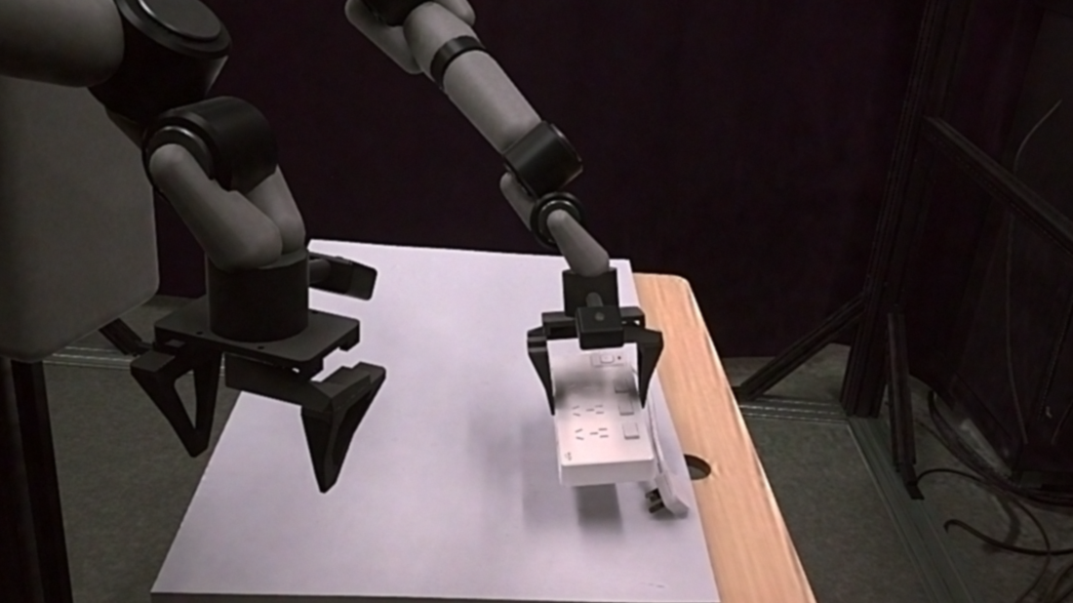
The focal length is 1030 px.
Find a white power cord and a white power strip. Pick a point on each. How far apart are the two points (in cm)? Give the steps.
White power cord: pixel (674, 492), depth ≈ 101.3 cm
White power strip: pixel (592, 453), depth ≈ 97.1 cm
Offset in the image plane ≈ 9.3 cm
Depth offset = 101.3 − 97.1 = 4.2 cm
Straight-line distance = √(offset in the image plane² + depth offset²) = √(9.3² + 4.2²) = 10.2 cm
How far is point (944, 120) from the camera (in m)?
2.229
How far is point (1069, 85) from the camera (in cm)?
208.6
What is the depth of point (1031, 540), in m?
2.153
